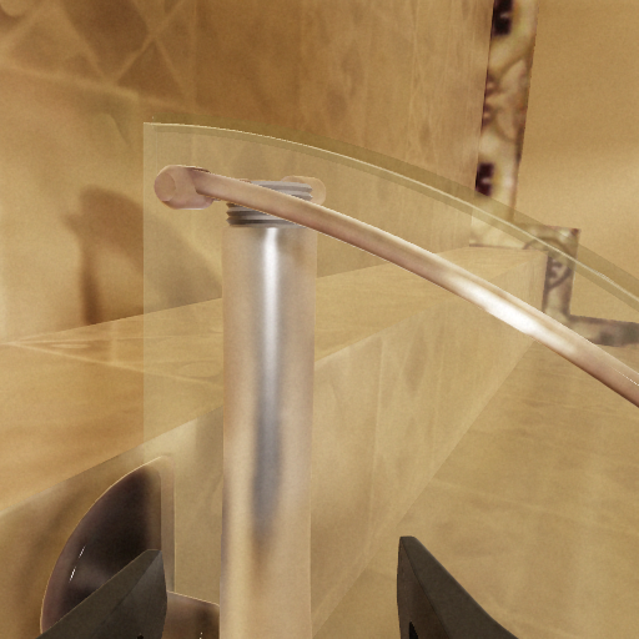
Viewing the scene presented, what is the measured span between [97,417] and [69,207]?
0.169m

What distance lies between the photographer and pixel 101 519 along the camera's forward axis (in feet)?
0.544

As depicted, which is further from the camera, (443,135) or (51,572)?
(443,135)

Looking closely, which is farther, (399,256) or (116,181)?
(116,181)

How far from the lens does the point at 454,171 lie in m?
1.033

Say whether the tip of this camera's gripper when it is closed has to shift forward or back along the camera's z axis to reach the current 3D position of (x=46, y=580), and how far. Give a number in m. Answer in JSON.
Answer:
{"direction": "forward", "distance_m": 0.047}

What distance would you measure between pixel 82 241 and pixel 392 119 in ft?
1.653

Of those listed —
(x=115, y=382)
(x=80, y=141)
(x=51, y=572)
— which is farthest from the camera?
(x=80, y=141)

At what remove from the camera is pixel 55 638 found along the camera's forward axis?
79mm

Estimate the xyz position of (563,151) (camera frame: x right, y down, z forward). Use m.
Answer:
(0.450, -0.310, 1.093)

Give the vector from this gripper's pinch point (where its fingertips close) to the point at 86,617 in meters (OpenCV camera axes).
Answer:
(-0.026, -0.006, -0.030)

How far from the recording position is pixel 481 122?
1153 mm

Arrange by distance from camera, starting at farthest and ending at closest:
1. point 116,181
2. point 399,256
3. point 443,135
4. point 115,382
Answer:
point 443,135 > point 116,181 > point 115,382 > point 399,256

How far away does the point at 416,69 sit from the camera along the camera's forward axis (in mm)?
794

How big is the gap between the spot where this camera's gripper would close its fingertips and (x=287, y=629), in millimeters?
34

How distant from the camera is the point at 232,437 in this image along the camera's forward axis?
0.440 ft

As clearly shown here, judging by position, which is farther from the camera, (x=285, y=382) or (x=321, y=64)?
(x=321, y=64)

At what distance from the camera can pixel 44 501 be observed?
157mm

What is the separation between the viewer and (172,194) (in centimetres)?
10.5

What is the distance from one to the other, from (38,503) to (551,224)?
1118 millimetres

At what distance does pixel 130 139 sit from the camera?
0.366 metres

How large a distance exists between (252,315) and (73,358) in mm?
187

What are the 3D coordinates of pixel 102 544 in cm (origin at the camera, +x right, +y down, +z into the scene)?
(-6.0, 6.3, 16.5)

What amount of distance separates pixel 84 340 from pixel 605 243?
101.5cm

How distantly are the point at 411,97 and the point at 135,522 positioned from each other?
0.733m

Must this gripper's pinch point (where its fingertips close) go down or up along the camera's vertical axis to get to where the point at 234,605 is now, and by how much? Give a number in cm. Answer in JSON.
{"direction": "down", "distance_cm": 1.8}

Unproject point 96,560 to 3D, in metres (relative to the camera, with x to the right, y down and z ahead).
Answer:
(-0.062, 0.067, 0.164)
